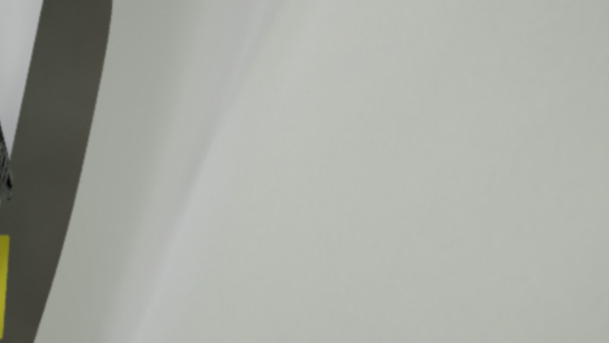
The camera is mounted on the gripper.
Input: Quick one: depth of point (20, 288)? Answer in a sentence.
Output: The z-distance from the camera to point (20, 288) is 89.7 cm.
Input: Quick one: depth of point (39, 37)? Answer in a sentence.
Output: The z-distance from the camera to point (39, 37) is 94.6 cm.
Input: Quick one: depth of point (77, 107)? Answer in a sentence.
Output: The z-distance from the camera to point (77, 107) is 95.4 cm.
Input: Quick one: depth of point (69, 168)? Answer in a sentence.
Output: The z-distance from the camera to point (69, 168) is 94.0 cm.
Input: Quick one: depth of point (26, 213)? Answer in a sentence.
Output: The z-distance from the camera to point (26, 213) is 91.1 cm.
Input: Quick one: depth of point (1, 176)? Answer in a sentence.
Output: The z-distance from the camera to point (1, 176) is 17.9 cm.
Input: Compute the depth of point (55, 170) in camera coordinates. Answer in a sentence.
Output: Measured from the camera, point (55, 170) is 93.2 cm away.
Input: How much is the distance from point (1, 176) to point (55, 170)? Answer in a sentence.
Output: Point (55, 170) lies at a distance from point (1, 176) of about 78.7 cm.
